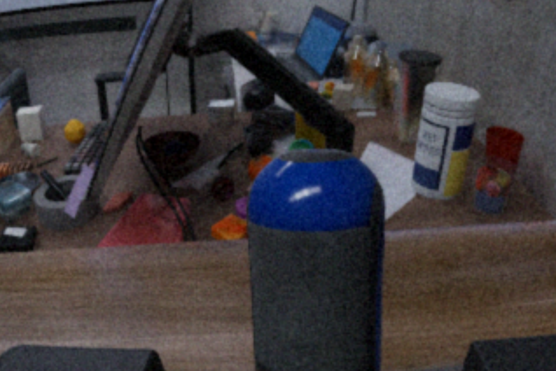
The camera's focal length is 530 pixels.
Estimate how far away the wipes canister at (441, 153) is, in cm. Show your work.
True size ≈ 22.7 cm
Edge pixels: (433, 199), (454, 84)
Size in the image = √((454 − 433)² + (199 − 84)²) = 117 px
Distance from the camera = focal length × true size ÷ size in the image = 530 × 22.7 ÷ 117 = 102.8 cm
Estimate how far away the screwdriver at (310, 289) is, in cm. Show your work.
True size ≈ 3.1 cm
Edge pixels: (252, 289), (382, 289)
Size in the image = 382 − 252 = 130 px
Distance from the camera = focal length × true size ÷ size in the image = 530 × 3.1 ÷ 130 = 12.6 cm
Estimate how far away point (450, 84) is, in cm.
98.4
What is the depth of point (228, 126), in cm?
126.8
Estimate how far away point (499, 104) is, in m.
1.182
